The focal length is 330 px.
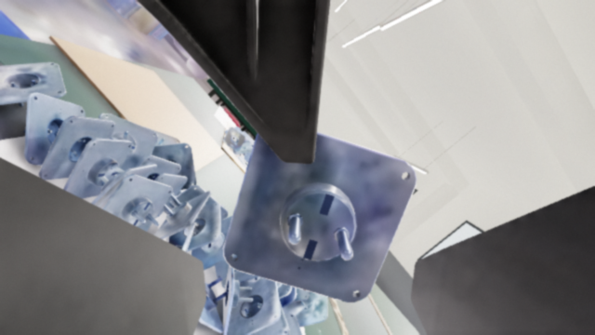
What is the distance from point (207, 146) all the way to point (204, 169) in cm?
15.5

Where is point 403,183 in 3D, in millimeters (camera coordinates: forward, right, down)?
(128, 41, 6)

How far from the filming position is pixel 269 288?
380 millimetres

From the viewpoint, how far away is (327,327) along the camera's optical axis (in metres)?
0.666

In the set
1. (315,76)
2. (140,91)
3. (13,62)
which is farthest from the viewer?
(140,91)

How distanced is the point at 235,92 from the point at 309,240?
0.198 feet

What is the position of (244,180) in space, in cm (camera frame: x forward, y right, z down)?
(12.8, -2.0, 0.5)

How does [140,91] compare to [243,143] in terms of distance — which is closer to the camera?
[140,91]

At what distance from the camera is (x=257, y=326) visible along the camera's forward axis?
0.344 m

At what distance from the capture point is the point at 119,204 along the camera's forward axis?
30.1cm

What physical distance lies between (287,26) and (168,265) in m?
0.083

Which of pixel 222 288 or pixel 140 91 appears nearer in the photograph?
pixel 222 288

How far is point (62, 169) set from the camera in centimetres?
30.8

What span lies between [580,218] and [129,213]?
12.99 inches

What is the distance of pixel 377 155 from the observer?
12.6cm

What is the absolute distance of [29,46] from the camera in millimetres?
446

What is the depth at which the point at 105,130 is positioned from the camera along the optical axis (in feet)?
1.095

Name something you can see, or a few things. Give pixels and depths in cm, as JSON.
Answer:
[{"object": "blue-grey square plate", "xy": [320, 249], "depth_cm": 12.5}, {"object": "blue-grey square plates", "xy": [232, 138], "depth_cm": 109.3}, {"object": "tan cardboard sheet", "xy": [141, 109], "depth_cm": 62.9}]
